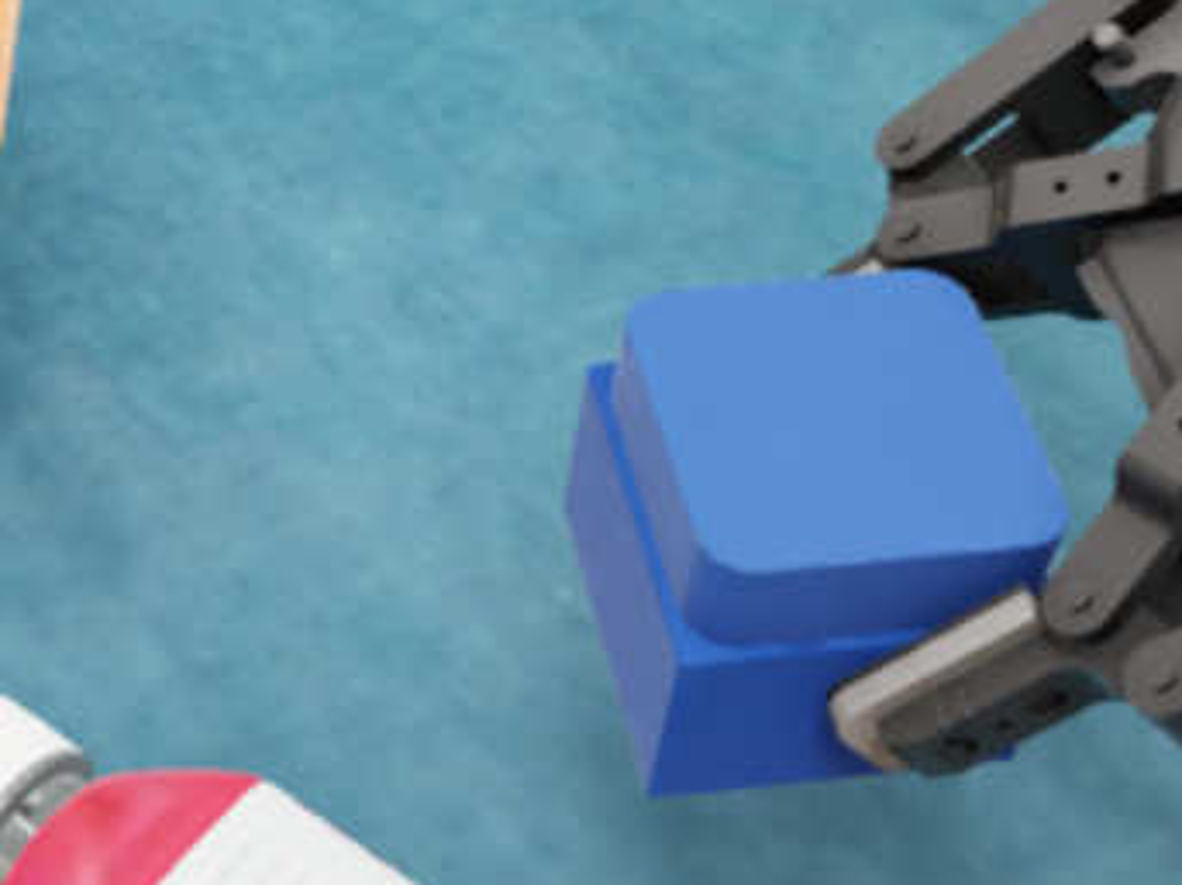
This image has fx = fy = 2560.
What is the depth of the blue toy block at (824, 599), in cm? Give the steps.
Real size: about 8.3 cm
Opposite edges: (790, 279), (844, 777)
Apparent size = sqrt((844 - 790)^2 + (777 - 279)^2) = 501 px
Distance = focal length * real size / apparent size = 2560 * 8.3 / 501 = 42.4 cm
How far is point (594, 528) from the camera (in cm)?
44.4
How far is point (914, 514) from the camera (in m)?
0.394
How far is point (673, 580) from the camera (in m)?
0.404
